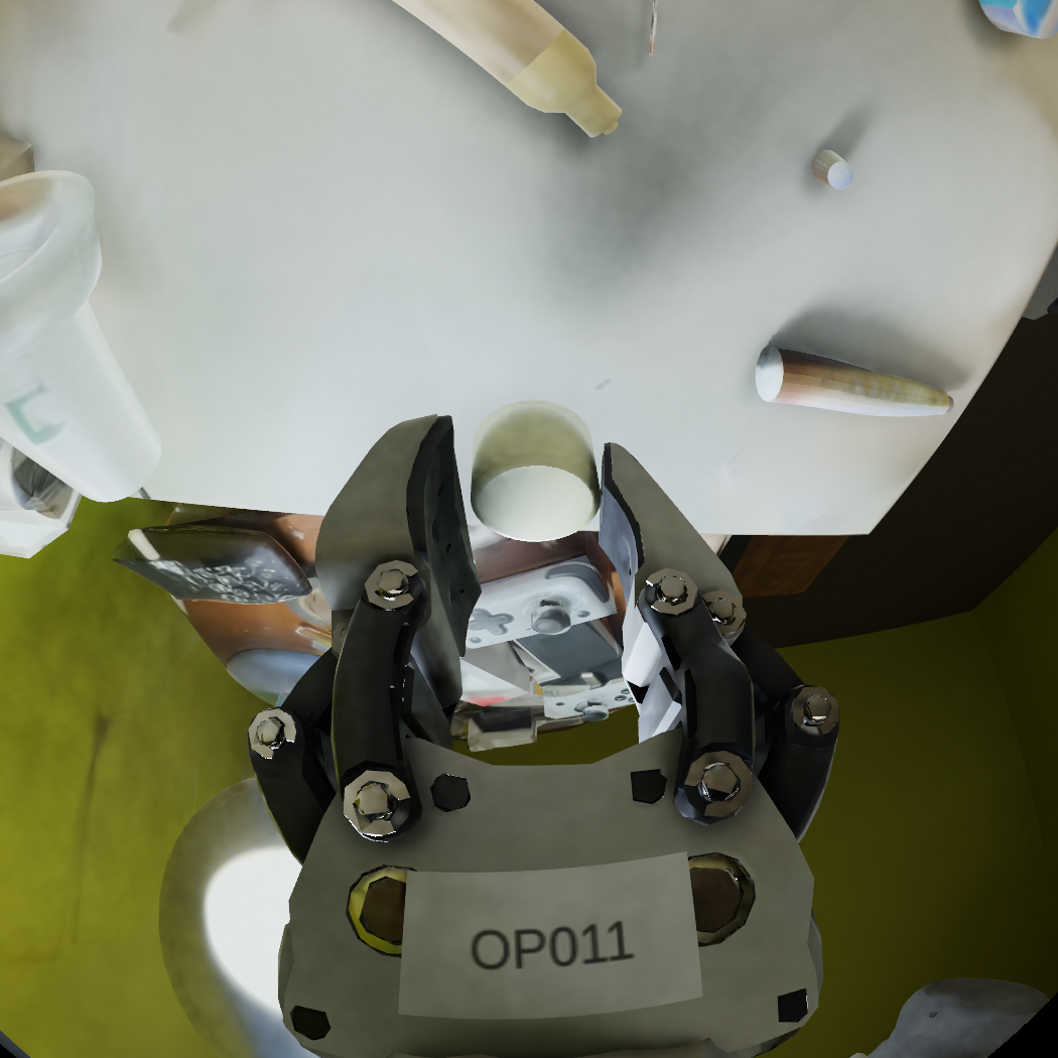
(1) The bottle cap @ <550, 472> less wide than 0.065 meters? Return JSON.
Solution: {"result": true}
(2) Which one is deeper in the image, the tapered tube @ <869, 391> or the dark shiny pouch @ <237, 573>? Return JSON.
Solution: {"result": "dark shiny pouch"}
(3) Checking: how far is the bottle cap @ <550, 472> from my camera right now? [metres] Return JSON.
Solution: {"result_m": 0.114}
